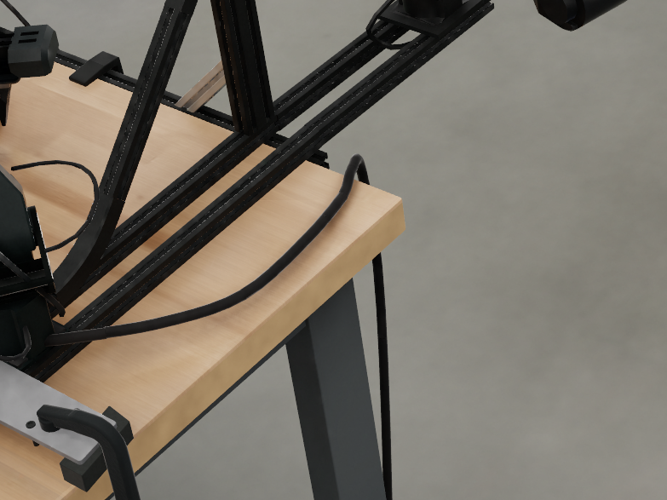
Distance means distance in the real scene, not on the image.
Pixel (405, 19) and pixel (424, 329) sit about one hundred seven centimetres from each other.
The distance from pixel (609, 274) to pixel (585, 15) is one hundred thirty-four centimetres.
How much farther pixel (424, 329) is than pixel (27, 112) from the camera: one hundred one centimetres.
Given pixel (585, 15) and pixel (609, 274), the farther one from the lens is pixel (609, 274).
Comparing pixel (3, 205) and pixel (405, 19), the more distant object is pixel (405, 19).
